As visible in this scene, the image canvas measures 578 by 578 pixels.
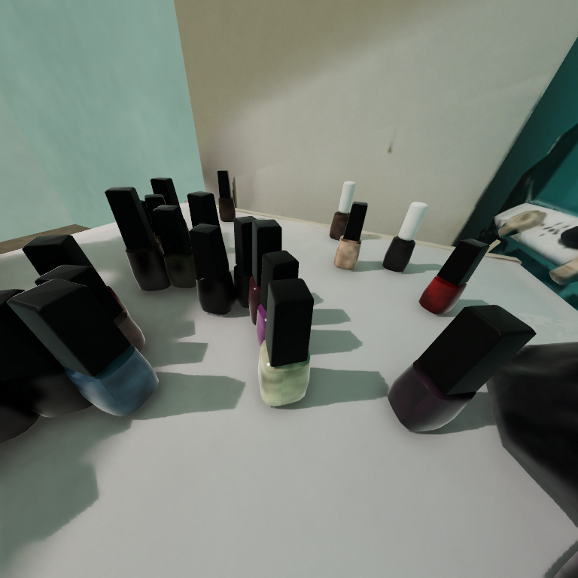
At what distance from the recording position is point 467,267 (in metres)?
0.169

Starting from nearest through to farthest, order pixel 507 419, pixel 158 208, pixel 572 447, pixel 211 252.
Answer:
pixel 572 447
pixel 507 419
pixel 211 252
pixel 158 208

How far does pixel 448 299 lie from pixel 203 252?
0.718 feet

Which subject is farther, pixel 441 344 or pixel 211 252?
pixel 211 252

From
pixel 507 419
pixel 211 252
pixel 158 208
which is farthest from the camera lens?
pixel 158 208

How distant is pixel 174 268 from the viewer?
19.1 centimetres

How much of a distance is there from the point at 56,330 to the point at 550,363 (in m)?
0.216

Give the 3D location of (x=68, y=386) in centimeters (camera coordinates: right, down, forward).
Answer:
(-11.0, 4.9, 10.0)

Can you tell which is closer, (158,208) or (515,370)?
(515,370)

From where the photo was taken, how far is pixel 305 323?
0.086 m

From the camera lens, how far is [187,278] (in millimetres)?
198

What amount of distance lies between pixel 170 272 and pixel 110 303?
0.077m

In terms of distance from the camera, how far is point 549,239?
290 millimetres

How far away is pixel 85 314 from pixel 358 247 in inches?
9.43

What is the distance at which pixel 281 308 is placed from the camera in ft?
0.256

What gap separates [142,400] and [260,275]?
100 mm

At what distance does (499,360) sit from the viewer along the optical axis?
0.081 meters

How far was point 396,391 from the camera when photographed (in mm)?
117

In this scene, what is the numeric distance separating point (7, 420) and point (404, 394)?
19.7 centimetres

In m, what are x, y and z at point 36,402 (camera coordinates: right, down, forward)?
(-0.124, 0.055, 0.098)

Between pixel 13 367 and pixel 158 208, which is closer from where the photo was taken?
pixel 13 367

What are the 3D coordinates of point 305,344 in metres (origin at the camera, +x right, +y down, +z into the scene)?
(0.008, 0.026, 0.094)

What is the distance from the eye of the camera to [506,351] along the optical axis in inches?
3.03
